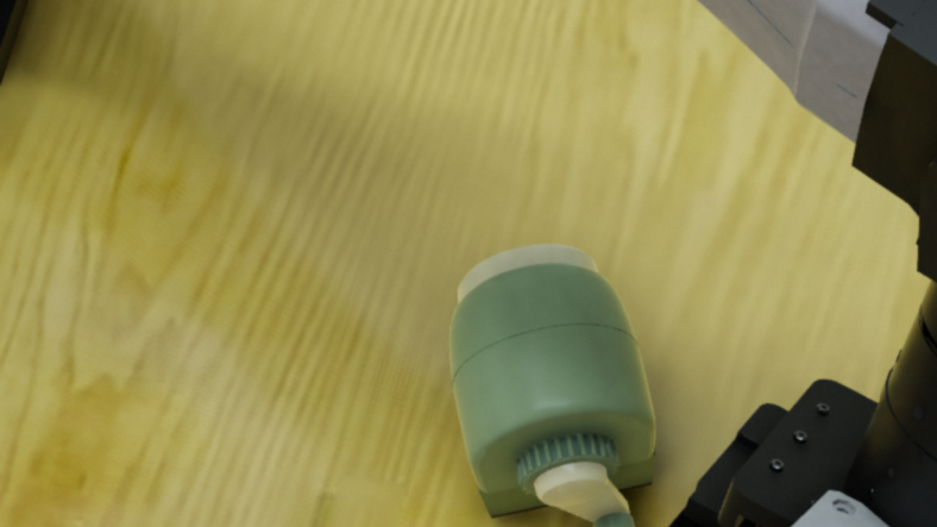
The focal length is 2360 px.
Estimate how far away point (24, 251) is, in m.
0.860
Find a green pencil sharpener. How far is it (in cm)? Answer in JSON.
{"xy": [577, 355], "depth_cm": 74.9}
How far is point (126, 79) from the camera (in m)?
0.888
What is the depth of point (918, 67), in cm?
45.9
